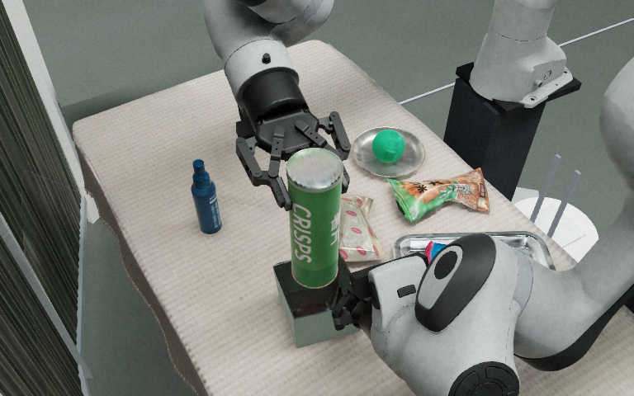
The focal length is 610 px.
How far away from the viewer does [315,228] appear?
726 millimetres

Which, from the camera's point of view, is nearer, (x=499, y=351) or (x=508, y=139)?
(x=499, y=351)

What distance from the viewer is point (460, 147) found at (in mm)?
1413

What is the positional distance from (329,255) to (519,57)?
663mm

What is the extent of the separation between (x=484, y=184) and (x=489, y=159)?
0.287 metres

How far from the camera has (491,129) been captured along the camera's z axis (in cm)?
128.2

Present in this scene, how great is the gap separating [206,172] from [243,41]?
25.6cm

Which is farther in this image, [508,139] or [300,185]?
[508,139]

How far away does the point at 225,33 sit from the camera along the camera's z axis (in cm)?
78.6

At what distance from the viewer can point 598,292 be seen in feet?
1.935

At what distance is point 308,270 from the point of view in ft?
2.605

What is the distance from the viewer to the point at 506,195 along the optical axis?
1507 mm

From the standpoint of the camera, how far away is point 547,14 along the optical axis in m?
1.134

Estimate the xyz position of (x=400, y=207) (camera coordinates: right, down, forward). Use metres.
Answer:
(0.144, 0.016, 1.041)

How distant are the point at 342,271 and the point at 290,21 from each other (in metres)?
0.376

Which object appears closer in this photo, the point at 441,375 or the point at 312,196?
the point at 441,375

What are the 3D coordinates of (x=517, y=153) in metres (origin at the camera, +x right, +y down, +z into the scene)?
(0.460, -0.103, 1.394)
